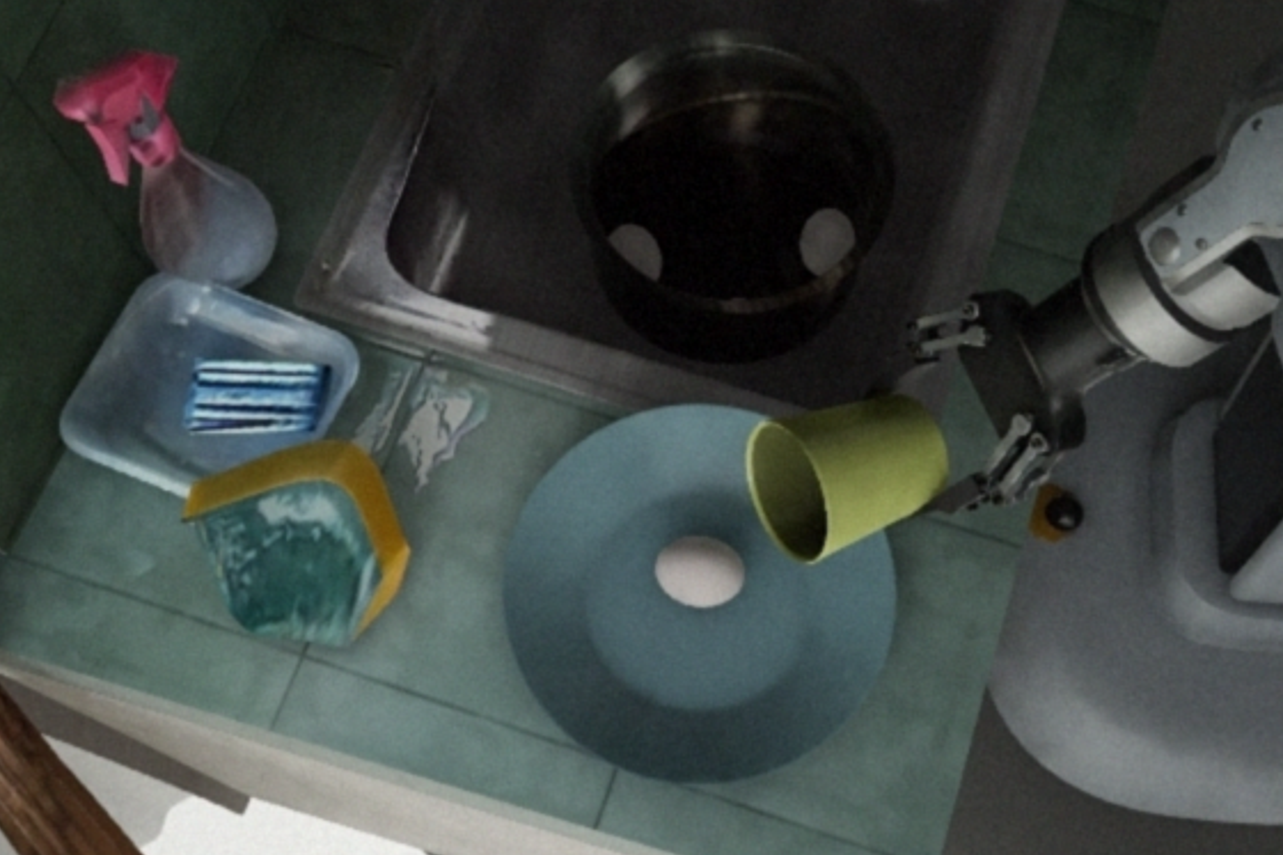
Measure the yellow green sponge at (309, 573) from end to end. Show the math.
Real size ≈ 12.2 cm
Edges: (265, 456), (337, 646)
Size in pixels = √((337 - 265)² + (646 - 456)²) = 203 px
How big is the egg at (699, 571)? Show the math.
Real size ≈ 5.2 cm
Edges: (655, 571), (744, 571)
Size in pixels = 744 - 655 = 89 px
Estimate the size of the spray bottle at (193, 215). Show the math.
Real size ≈ 8.8 cm
Edges: (142, 203), (276, 235)
Size in pixels = √((276 - 142)² + (235 - 203)²) = 138 px
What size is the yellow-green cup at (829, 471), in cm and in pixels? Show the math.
Real size ≈ 11.2 cm
Edges: (756, 508), (933, 419)
Size in pixels = √((933 - 756)² + (508 - 419)²) = 198 px
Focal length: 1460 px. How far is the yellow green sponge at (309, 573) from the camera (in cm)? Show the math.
Distance from the camera = focal length · real size / size in pixels = 1460 · 12.2 / 203 = 87.7 cm
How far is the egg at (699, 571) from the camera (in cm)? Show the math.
Distance from the camera = focal length · real size / size in pixels = 1460 · 5.2 / 89 = 85.3 cm
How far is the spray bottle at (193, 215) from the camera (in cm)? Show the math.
Distance from the camera = focal length · real size / size in pixels = 1460 · 8.8 / 138 = 93.1 cm
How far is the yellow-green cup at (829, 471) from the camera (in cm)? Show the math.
Distance from the camera = focal length · real size / size in pixels = 1460 · 11.2 / 198 = 82.6 cm
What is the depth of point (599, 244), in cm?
100.0
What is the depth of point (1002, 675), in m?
1.60
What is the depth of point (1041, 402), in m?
0.73
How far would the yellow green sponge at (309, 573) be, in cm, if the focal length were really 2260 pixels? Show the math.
Distance from the camera = focal length · real size / size in pixels = 2260 · 12.2 / 203 = 135.8 cm
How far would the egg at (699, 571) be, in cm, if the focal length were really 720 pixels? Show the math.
Distance from the camera = focal length · real size / size in pixels = 720 · 5.2 / 89 = 42.1 cm
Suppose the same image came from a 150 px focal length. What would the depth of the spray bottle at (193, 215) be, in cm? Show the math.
Distance from the camera = focal length · real size / size in pixels = 150 · 8.8 / 138 = 9.6 cm
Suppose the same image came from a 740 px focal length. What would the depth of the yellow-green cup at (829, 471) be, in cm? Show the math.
Distance from the camera = focal length · real size / size in pixels = 740 · 11.2 / 198 = 41.9 cm
